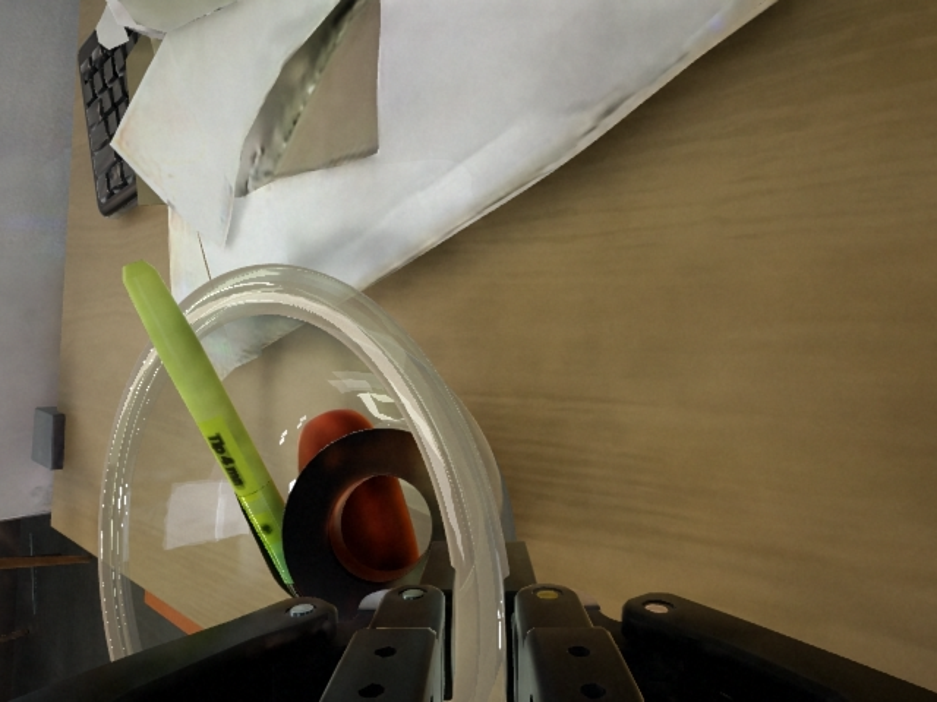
What's the distance from my viewpoint to the yellow-green pen near 166,321 in metres? Answer in JSON.
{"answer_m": 0.174}
Quick question, how long is the yellow-green pen near 166,321 in metres? Answer in JSON.
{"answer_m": 0.083}
